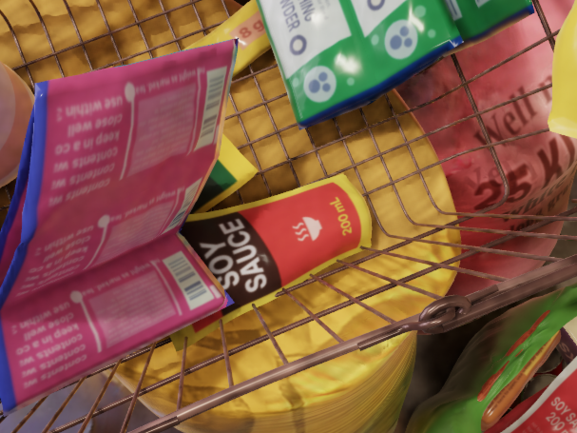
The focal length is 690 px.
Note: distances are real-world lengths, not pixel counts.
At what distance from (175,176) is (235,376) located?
164 millimetres

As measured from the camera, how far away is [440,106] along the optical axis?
545mm

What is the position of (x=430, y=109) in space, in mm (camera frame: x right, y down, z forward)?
(111, -83, 543)

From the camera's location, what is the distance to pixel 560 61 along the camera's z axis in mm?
176

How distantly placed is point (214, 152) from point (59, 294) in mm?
111

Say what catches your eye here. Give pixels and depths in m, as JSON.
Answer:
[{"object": "green plastic bag", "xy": [431, 420], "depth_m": 0.647}, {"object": "pink sachet strip", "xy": [63, 283], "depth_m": 0.325}, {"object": "wire basket", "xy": [514, 287], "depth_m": 0.274}]

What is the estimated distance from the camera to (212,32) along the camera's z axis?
0.478 m

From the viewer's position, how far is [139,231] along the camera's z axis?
1.116 ft

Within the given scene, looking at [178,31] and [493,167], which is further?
[493,167]

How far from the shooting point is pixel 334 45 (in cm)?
44.1

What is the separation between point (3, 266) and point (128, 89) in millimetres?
100

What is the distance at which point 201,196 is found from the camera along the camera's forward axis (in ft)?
1.474

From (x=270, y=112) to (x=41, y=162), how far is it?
0.238 m

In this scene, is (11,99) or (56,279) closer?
(56,279)

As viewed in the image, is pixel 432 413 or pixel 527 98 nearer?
pixel 527 98

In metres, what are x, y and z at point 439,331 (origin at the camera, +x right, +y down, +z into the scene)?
(0.058, 0.044, 0.265)

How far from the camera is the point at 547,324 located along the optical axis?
0.619m

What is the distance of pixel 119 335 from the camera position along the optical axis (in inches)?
13.57
